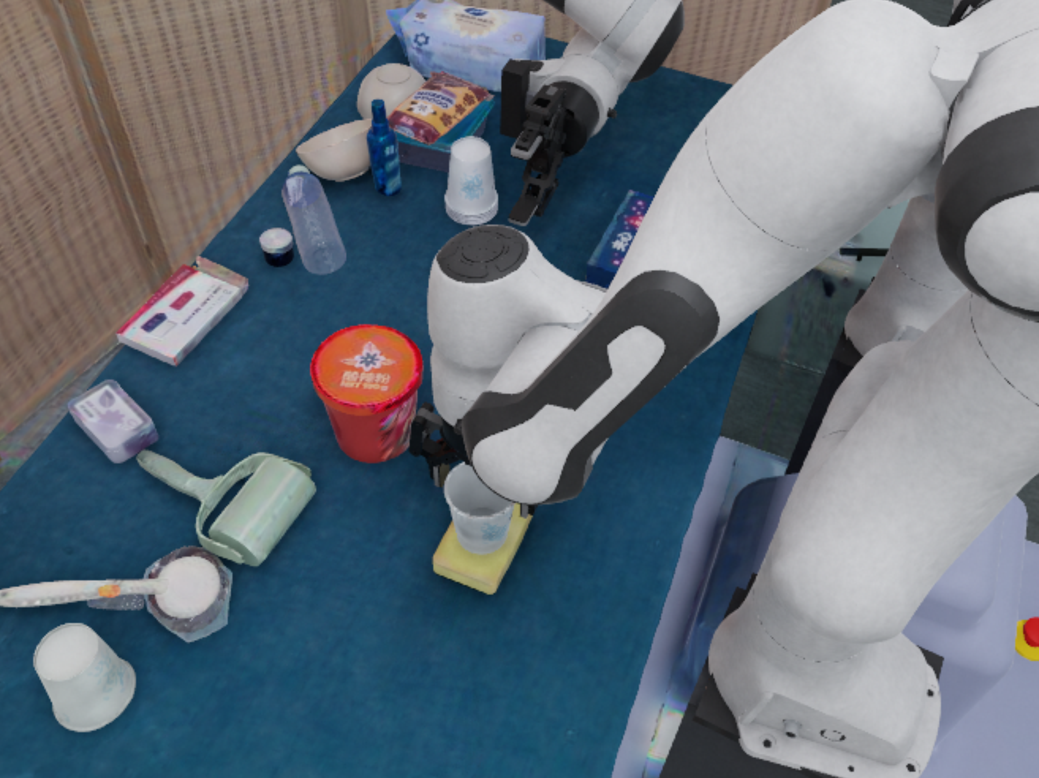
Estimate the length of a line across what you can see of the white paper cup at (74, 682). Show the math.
Real size ≈ 7.0 cm
Endpoints: (52, 705), (108, 648)
Apparent size = √((108 − 52)² + (705 − 648)²) = 80 px
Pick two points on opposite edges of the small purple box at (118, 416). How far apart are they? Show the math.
Real size ≈ 5.9 cm
Endpoints: (93, 439), (134, 402)
Apparent size = √((134 − 93)² + (439 − 402)²) = 55 px
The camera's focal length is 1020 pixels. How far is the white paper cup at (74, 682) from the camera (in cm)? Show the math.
Distance from the camera = focal length × real size ÷ apparent size = 1020 × 7.0 ÷ 80 = 89.2 cm
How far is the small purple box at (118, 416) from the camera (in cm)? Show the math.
Distance from the camera = focal length × real size ÷ apparent size = 1020 × 5.9 ÷ 55 = 109.4 cm
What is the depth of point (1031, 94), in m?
0.445
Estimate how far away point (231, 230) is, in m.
1.375
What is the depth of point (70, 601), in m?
0.981
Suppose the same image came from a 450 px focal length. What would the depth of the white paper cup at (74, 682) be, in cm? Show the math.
Distance from the camera = focal length × real size ÷ apparent size = 450 × 7.0 ÷ 80 = 39.4 cm
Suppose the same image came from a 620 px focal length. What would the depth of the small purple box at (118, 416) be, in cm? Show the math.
Distance from the camera = focal length × real size ÷ apparent size = 620 × 5.9 ÷ 55 = 66.5 cm
